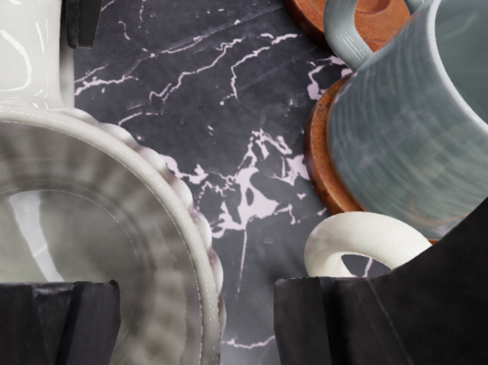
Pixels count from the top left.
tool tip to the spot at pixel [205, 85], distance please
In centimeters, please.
16.4 centimeters

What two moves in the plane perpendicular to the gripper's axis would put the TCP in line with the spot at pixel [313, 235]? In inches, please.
1.8 inches to the right and 1.4 inches down

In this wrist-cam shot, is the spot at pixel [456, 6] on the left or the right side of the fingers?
Right

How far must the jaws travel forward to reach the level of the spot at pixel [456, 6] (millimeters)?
134 millimeters

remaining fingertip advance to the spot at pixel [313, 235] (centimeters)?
6.2 centimeters

